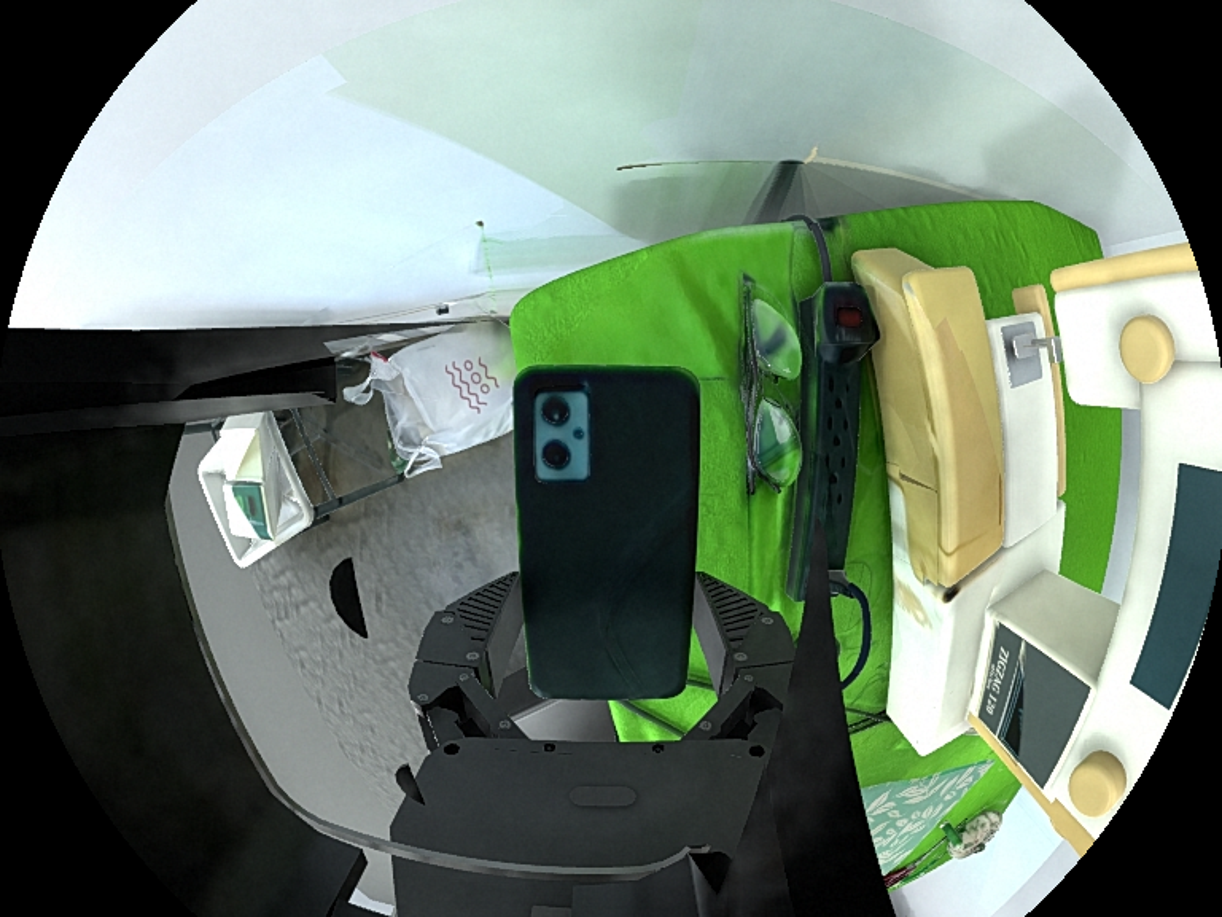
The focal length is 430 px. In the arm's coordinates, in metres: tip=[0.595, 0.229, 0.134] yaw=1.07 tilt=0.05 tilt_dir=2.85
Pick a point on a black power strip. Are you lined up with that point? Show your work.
Black power strip: pixel (836, 312)
Spot straight below the gripper: (610, 532)
Gap right in the image ≈ 0.153 m
Gap up in the image ≈ 0.157 m
Image right, in the arm's axes = (cos(yaw), sin(yaw)) = (cos(1.07), sin(1.07)) = (0.480, 0.877)
Image up, in the arm's axes = (-sin(yaw), cos(yaw)) = (-0.877, 0.480)
Move = gap right * image right + gap up * image up = 0.153 * (0.480, 0.877) + 0.157 * (-0.877, 0.480) = (-0.064, 0.210) m
Target = tip + move = (0.595, 0.229) + (-0.064, 0.210) = (0.531, 0.439) m
Length of the move = sqrt((-0.064)^2 + 0.210^2) = 0.220 m
Lined up (within 0.02 m)? 0.220 >= 0.02, so no
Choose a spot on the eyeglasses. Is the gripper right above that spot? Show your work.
Eyeglasses: pixel (780, 433)
Spot straight below the gripper: (610, 532)
Gap right in the image ≈ 0.119 m
Gap up in the image ≈ 0.073 m
Image right, in the arm's axes = (cos(yaw), sin(yaw)) = (cos(1.07), sin(1.07)) = (0.480, 0.877)
Image up, in the arm's axes = (-sin(yaw), cos(yaw)) = (-0.877, 0.480)
Move = gap right * image right + gap up * image up = 0.119 * (0.480, 0.877) + 0.073 * (-0.877, 0.480) = (-0.007, 0.139) m
Target = tip + move = (0.595, 0.229) + (-0.007, 0.139) = (0.588, 0.368) m
Length of the move = sqrt((-0.007)^2 + 0.139^2) = 0.139 m
Lined up (within 0.02 m)? 0.139 >= 0.02, so no
